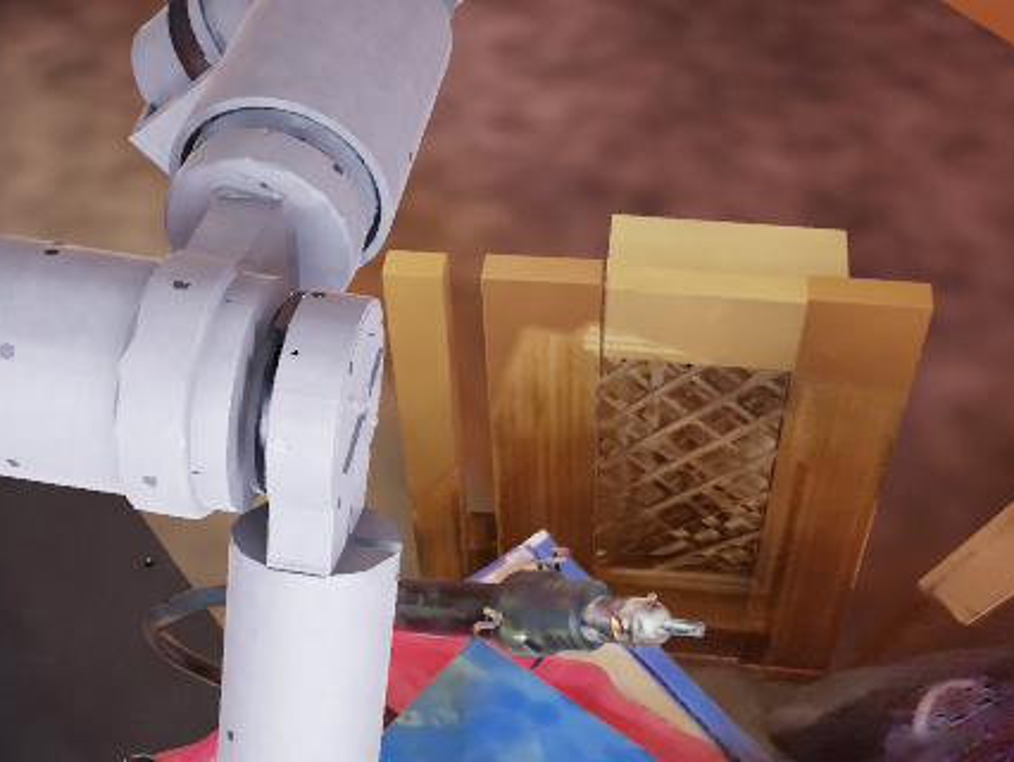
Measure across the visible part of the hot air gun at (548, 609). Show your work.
Physical size ≈ 4.4 cm
Opposite edges: (548, 569), (548, 656)
Apparent size = 656 - 569 = 87 px
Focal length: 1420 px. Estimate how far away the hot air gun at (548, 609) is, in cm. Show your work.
Depth = focal length * physical size / apparent size = 1420 * 4.4 / 87 = 71.8 cm
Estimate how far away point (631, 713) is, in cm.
83.4
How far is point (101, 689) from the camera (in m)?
1.271
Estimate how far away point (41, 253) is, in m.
0.377
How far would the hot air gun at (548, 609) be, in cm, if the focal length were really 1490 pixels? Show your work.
Depth = focal length * physical size / apparent size = 1490 * 4.4 / 87 = 75.4 cm
